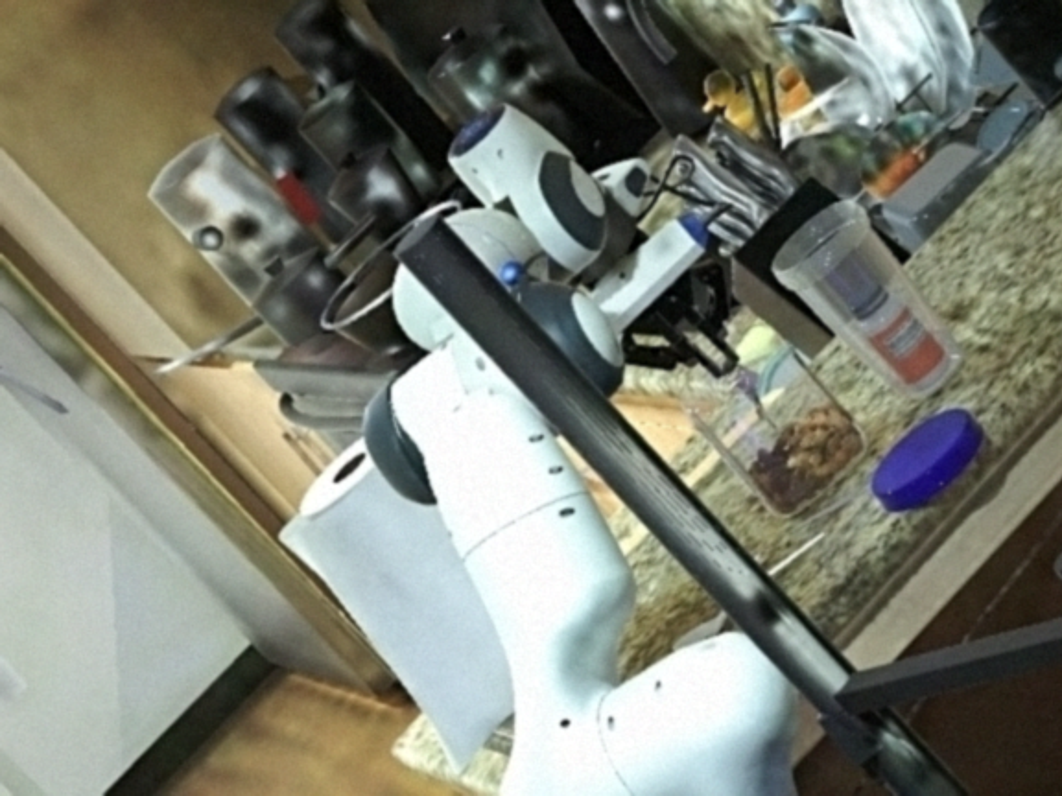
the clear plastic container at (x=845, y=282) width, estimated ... 0.09 meters
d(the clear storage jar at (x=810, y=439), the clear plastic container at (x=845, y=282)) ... 0.15 meters
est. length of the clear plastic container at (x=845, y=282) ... 0.20 meters
